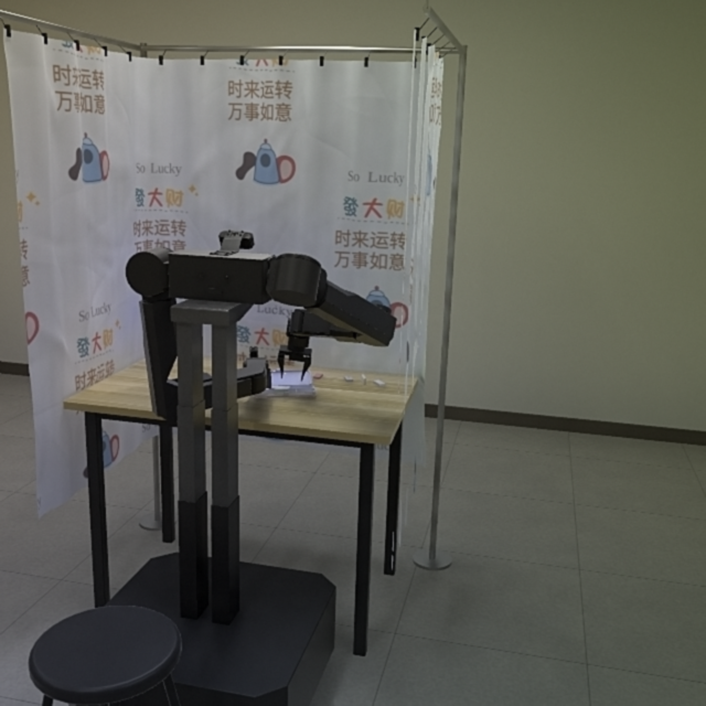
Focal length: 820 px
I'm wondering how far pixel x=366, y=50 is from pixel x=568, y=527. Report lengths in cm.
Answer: approximately 206 cm
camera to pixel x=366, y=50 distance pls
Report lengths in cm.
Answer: approximately 268 cm
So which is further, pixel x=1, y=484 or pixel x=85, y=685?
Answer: pixel x=1, y=484
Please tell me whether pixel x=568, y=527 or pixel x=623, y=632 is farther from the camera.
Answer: pixel x=568, y=527
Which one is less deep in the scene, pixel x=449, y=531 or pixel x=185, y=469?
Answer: pixel x=185, y=469
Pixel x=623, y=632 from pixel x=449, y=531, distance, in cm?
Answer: approximately 85 cm
